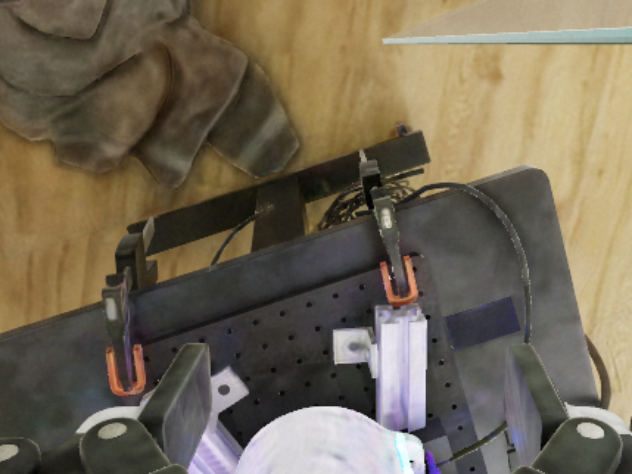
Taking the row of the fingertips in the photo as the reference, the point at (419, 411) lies below it.
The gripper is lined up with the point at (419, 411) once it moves 4.4 cm to the right and 23.5 cm down.
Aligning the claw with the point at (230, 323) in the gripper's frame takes 12.7 cm to the left and 15.8 cm down.
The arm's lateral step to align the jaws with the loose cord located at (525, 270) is 14.2 cm to the right.
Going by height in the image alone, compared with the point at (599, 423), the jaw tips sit higher.
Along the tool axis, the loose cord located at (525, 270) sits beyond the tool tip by 38.1 cm.
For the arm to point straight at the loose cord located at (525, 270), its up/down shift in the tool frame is 11.4 cm down.
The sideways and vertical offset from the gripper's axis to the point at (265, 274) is 9.6 cm to the left and 11.8 cm down.
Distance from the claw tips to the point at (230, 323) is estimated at 41.6 cm.
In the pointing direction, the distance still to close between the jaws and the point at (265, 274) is 38.0 cm.
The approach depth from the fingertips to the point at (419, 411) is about 34.5 cm.
